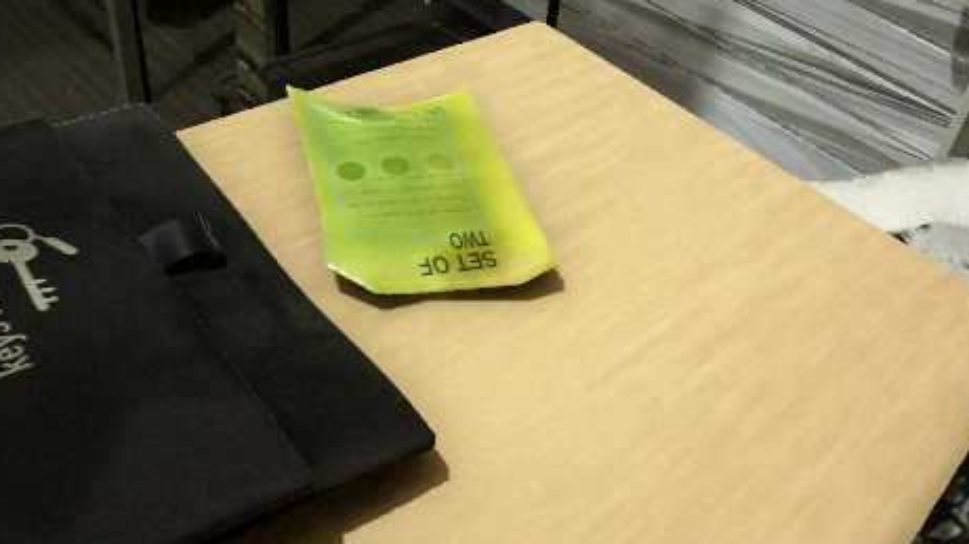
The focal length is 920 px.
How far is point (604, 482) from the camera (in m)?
0.214
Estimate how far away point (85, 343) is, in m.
0.194
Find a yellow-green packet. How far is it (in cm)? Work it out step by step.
Location: (402, 204)
Edge pixels: (319, 204), (506, 162)
Size in the image = √((506 − 319)² + (204 − 162)²) = 192 px
Physical size ≈ 5.9 cm
Distance from the camera = focal length × physical size / size in the image = 920 × 5.9 / 192 = 28.3 cm
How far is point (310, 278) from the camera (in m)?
0.247
